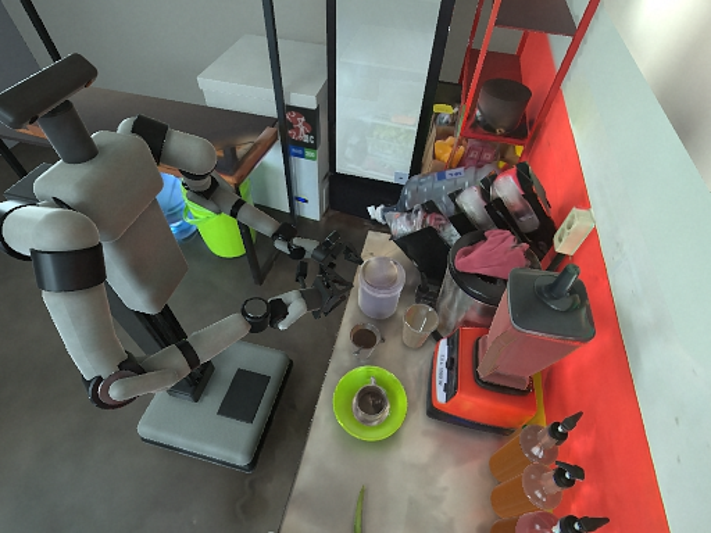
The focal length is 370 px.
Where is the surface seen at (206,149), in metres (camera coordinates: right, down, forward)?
(-0.331, -0.260, 0.831)

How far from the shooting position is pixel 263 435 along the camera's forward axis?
4.998 feet

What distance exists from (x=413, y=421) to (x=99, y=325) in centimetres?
70.2

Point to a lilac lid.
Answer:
(383, 281)

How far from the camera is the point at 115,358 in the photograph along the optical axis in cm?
63.1

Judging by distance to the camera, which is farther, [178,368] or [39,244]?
[178,368]

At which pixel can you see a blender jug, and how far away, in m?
[502, 346], 0.641 m

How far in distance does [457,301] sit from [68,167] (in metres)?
0.847

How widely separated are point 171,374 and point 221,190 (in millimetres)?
603

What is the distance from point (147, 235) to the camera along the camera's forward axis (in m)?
0.831

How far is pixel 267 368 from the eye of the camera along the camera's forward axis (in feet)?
5.278

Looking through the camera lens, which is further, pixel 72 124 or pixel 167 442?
pixel 167 442

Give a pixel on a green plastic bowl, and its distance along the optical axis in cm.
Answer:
[346,382], 93.6 cm

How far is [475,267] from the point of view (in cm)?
86.0

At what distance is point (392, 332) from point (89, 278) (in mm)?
742

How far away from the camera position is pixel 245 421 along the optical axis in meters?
1.462

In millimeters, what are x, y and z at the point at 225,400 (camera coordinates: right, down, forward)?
(-523, 540, 1509)

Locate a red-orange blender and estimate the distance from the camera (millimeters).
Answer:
(496, 411), 819 millimeters

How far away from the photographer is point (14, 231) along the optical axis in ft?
1.839

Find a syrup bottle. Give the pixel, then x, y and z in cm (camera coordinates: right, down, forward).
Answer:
[517,454], at (31.8, 37.0, 73.6)

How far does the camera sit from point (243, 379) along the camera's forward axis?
5.138ft

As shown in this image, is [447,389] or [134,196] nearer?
[134,196]
